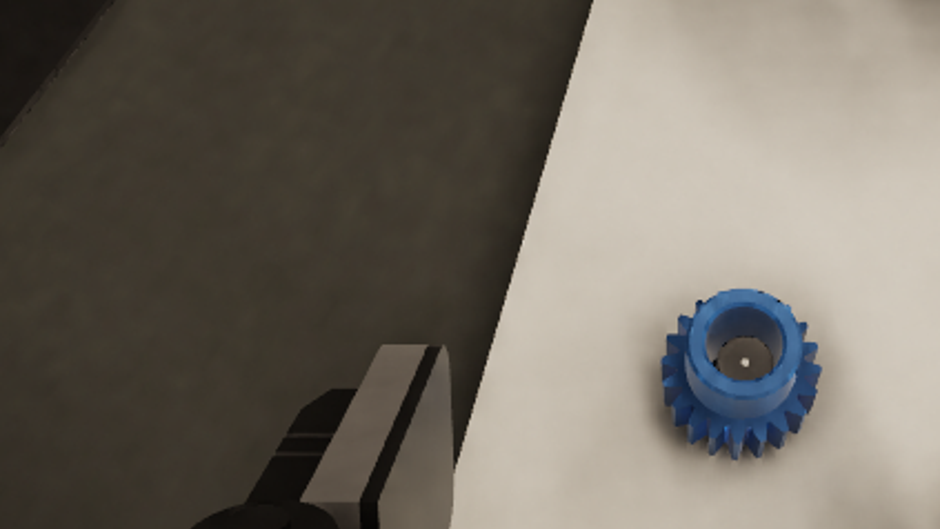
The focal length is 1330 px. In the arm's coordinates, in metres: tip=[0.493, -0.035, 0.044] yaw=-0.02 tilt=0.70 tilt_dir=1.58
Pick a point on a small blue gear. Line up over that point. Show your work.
Small blue gear: pixel (698, 345)
Going straight down, the gripper lands at: (717, 501)
Gap right in the picture ≈ -0.002 m
Gap up in the picture ≈ 0.017 m
Picture right, in the arm's axes = (cos(yaw), sin(yaw)) = (cos(-0.02), sin(-0.02)) = (1.000, -0.020)
Picture up, in the arm's axes = (-sin(yaw), cos(yaw)) = (0.020, 1.000)
Move = gap right × picture right + gap up × picture up = -0.002 × (1.000, -0.020) + 0.017 × (0.020, 1.000) = (-0.002, 0.017) m
New position = tip + move = (0.493, -0.035) + (-0.002, 0.017) = (0.491, -0.018) m
Distance to move = √((-0.002)² + 0.017²) = 0.017 m
Already lined up (within 0.02 m)? 0.017 < 0.02, so yes
